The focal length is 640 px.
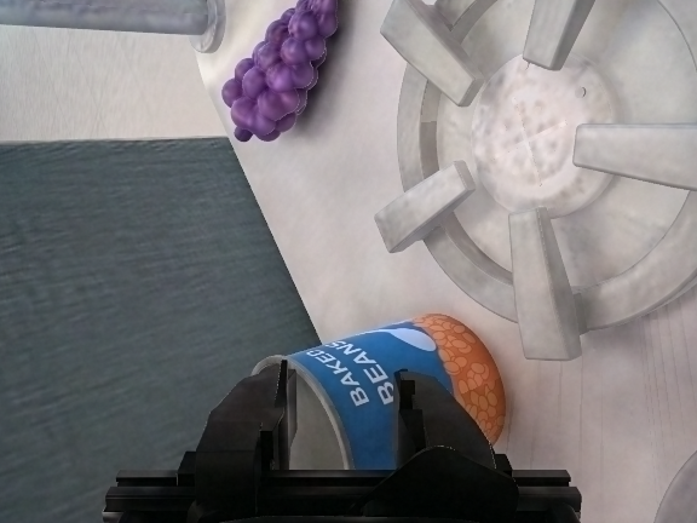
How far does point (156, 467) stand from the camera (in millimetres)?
315

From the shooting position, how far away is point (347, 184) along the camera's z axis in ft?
0.983

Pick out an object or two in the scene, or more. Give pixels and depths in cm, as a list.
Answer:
- purple grapes (266, 85): 28.8 cm

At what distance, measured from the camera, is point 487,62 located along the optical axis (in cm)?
22.5

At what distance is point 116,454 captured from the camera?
1.012ft

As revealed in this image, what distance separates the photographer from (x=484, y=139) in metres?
0.219

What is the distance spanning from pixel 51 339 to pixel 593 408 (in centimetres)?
25.6

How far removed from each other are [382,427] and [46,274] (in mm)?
219

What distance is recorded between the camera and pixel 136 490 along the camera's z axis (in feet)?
0.433

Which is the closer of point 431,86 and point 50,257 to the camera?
point 431,86

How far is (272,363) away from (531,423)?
99 millimetres

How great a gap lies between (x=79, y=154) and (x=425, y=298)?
0.793ft

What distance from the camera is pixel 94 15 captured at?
0.325 m

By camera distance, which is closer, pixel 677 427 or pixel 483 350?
pixel 677 427

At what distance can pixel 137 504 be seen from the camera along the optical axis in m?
0.131

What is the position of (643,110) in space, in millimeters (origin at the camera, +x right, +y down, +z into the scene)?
(85, -44, 185)

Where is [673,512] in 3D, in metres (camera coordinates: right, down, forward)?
(0.101, 0.078, 0.199)

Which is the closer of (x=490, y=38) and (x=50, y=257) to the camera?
(x=490, y=38)
